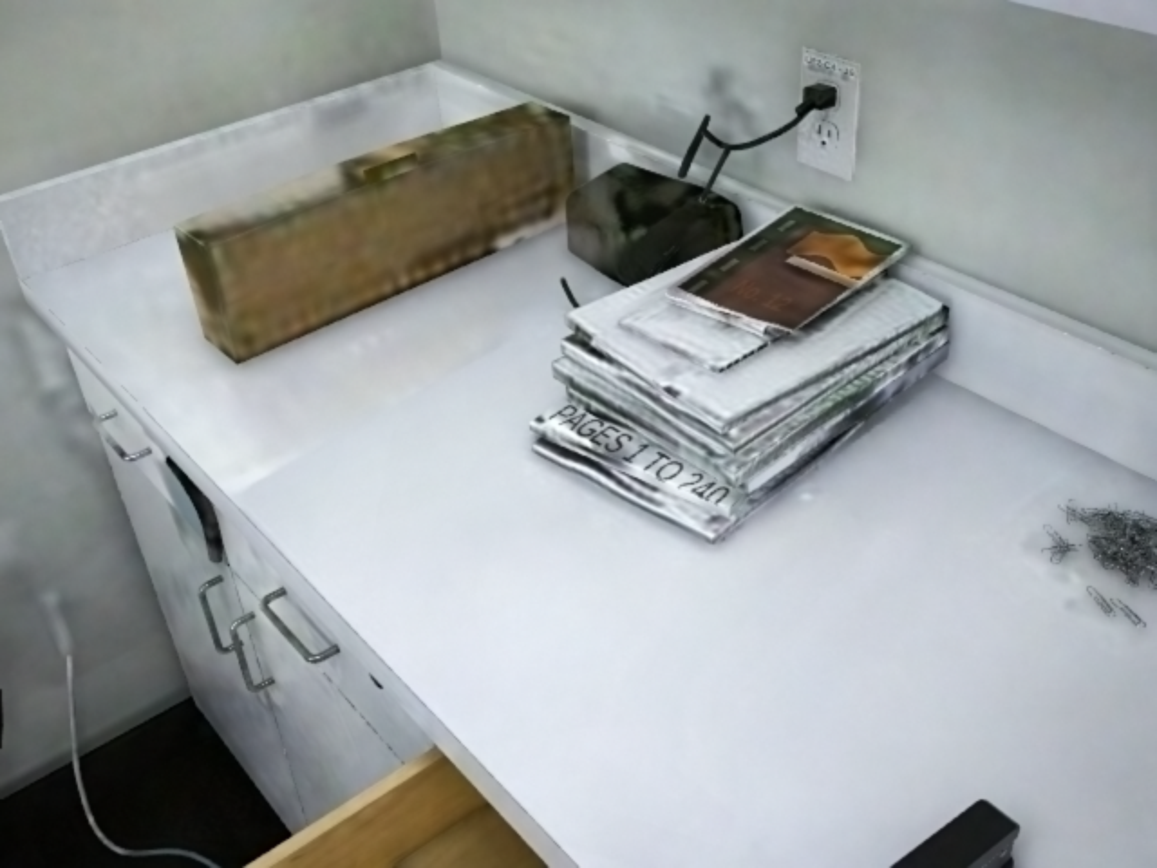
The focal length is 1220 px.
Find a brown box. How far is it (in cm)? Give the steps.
Location: (349, 230)
Edge pixels: (359, 155), (409, 288)
Apparent span = √((409 - 359)² + (288 - 155)²) = 142 px
True span ≈ 15.3 cm
Distance from the camera = focal length · true span / apparent span = 1220 · 15.3 / 142 = 131.5 cm
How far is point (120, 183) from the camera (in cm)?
146.0
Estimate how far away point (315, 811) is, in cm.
148.5
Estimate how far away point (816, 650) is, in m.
0.89
